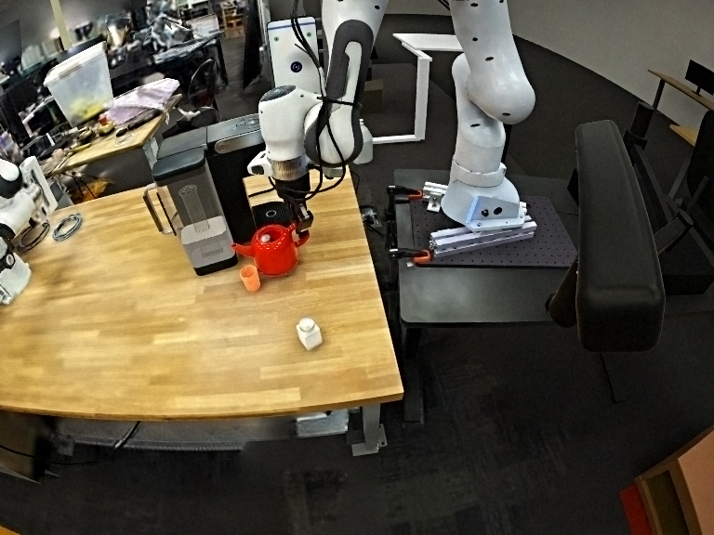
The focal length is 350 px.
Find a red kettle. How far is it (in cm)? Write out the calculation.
Location: (277, 252)
Endpoints: (263, 227), (288, 272)
Size in pixels = sqrt((288 - 263)^2 + (272 - 227)^2) = 51 px
Physical size ≈ 12.2 cm
Depth = focal length * physical size / size in pixels = 350 * 12.2 / 51 = 83.7 cm
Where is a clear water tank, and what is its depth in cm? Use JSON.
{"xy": [204, 243], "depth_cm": 78.0}
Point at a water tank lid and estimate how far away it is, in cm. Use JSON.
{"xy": [182, 163], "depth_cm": 64.3}
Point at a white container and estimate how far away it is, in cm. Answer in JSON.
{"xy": [310, 330], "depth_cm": 65.4}
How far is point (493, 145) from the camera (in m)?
0.68
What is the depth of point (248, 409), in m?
0.61
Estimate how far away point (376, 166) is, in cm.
256.9
